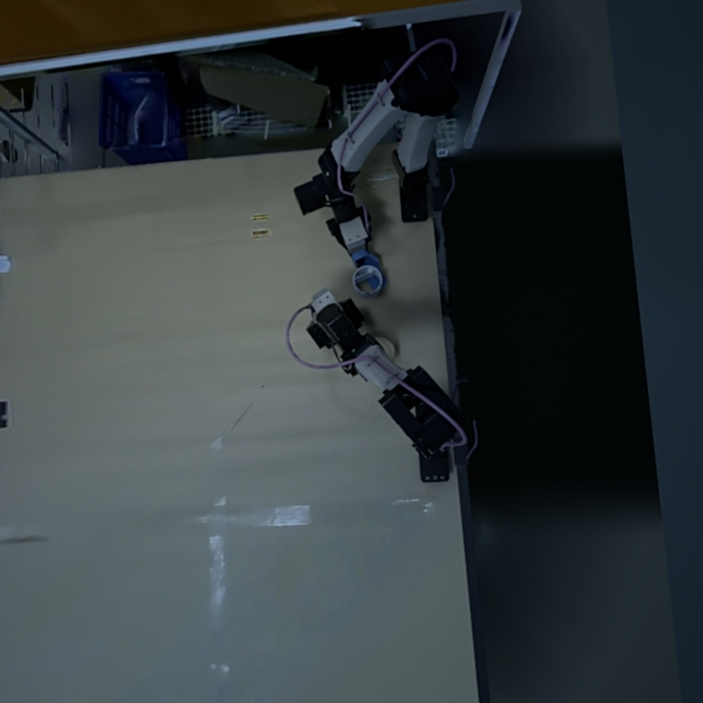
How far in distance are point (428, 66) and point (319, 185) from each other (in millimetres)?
317

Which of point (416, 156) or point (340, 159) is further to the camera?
point (416, 156)

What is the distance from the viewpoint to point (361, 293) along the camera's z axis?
1149 mm

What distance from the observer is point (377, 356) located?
849mm

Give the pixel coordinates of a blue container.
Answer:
[148,111]

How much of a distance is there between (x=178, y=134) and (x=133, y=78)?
0.26 metres

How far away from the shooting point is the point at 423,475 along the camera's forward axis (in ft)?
3.57

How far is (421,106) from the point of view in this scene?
0.80 meters

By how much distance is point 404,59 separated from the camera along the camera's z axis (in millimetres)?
783

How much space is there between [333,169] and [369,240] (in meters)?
0.18

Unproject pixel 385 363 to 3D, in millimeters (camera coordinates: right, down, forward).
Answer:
(62, 22, 814)

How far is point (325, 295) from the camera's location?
1.03 m

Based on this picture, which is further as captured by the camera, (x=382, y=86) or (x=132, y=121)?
(x=132, y=121)

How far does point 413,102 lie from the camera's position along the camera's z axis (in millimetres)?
776

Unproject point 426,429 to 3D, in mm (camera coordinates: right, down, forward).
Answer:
(118, 124, 716)

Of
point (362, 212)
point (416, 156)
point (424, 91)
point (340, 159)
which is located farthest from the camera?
point (362, 212)

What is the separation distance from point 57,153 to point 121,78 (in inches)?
16.87

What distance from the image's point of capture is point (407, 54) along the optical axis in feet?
2.58

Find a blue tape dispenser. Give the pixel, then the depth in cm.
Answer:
[368,262], 119.6 cm
